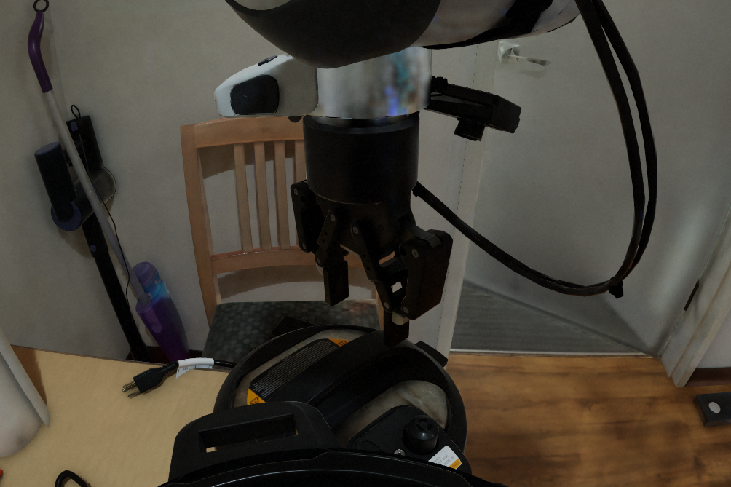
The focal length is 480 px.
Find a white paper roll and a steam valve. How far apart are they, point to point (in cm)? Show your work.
White paper roll: at (7, 397), depth ≈ 39.6 cm
Steam valve: at (415, 440), depth ≈ 39.1 cm
Gap in the image plane ≈ 42.2 cm
Depth gap = 39.6 − 39.1 = 0.5 cm
Distance = √(gap in the image plane² + depth gap²) = √(42.2² + 0.5²) = 42.2 cm
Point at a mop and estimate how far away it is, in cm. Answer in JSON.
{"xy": [170, 326], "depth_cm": 128.9}
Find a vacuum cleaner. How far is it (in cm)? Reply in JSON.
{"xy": [51, 158], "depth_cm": 87.0}
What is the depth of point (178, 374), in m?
0.53
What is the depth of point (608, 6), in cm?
109.6
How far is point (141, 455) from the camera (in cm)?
44.2
